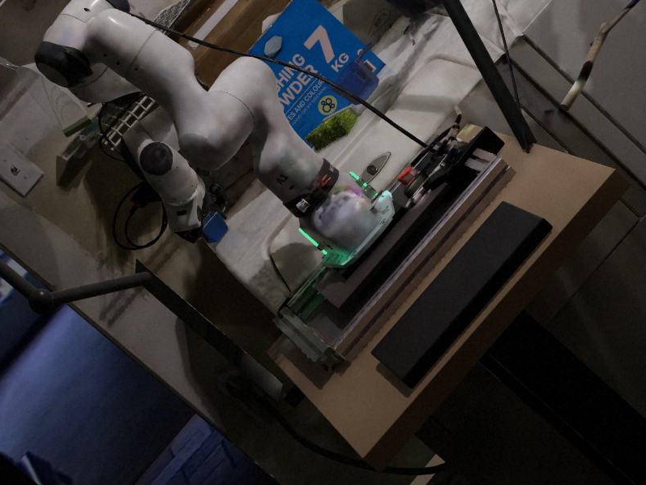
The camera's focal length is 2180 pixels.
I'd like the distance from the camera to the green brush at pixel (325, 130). 4.44 m or so.
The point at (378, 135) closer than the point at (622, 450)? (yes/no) No
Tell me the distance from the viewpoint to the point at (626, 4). Looks like 4.27 m.
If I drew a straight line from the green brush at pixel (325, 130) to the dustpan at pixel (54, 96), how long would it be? About 0.66 m apart.
